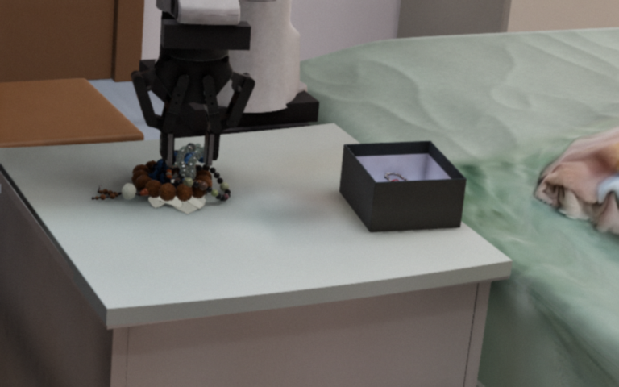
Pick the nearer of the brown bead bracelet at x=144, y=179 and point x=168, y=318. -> point x=168, y=318
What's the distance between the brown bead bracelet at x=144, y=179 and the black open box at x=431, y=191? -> 1.0 feet
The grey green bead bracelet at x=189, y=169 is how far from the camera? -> 5.9 feet
